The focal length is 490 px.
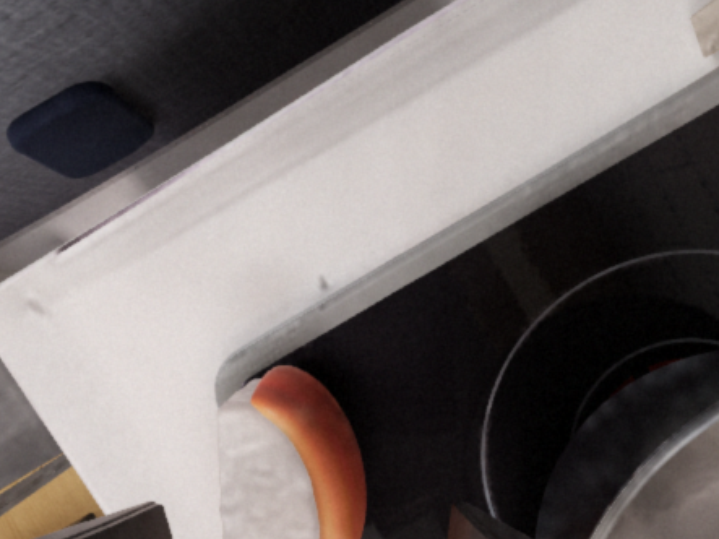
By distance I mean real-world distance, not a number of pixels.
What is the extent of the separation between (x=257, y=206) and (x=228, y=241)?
12 millimetres

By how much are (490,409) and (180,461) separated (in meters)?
0.09

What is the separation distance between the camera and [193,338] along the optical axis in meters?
0.14

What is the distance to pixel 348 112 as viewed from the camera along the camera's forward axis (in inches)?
5.29

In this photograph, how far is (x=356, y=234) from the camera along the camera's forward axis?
0.443ft

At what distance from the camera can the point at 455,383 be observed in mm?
131

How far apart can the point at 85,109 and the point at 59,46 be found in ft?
0.11

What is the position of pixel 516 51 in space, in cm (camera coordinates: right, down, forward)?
(4.1, -5.7, 13.3)

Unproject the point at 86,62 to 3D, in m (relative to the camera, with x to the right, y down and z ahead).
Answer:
(-0.110, -0.083, 0.206)

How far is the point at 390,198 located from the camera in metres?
0.14

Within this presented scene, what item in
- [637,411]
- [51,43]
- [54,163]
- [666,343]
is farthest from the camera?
[54,163]

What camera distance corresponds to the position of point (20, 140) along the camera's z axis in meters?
0.21

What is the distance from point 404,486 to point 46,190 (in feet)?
0.87

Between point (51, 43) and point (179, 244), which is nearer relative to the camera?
point (179, 244)

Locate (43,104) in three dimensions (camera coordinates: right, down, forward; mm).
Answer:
(-131, -68, 211)

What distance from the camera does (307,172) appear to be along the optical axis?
135 mm

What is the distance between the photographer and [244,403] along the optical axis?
0.353ft

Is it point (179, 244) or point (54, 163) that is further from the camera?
point (54, 163)

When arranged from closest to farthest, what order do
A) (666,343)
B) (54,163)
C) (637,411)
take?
(637,411), (666,343), (54,163)

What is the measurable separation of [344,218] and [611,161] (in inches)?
2.78

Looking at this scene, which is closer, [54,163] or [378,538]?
[378,538]

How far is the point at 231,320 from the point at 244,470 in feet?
0.14

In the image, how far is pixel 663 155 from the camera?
0.13 metres
